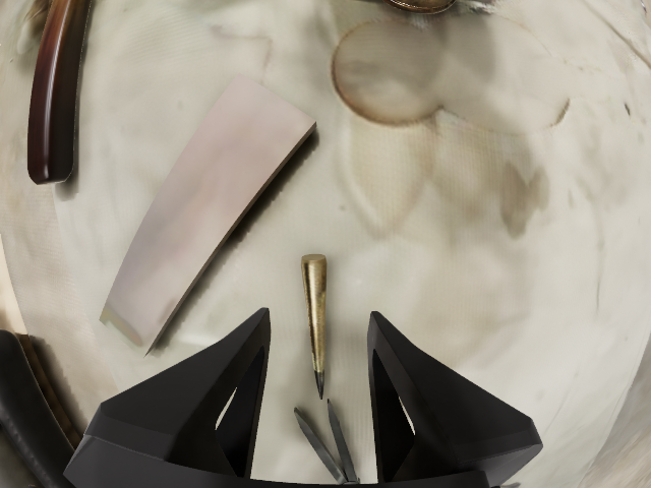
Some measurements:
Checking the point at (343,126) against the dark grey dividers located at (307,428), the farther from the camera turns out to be the dark grey dividers located at (307,428).
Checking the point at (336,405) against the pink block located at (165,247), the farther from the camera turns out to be the point at (336,405).
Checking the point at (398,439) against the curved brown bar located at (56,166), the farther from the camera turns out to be the curved brown bar located at (56,166).
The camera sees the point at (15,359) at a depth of 176 mm.
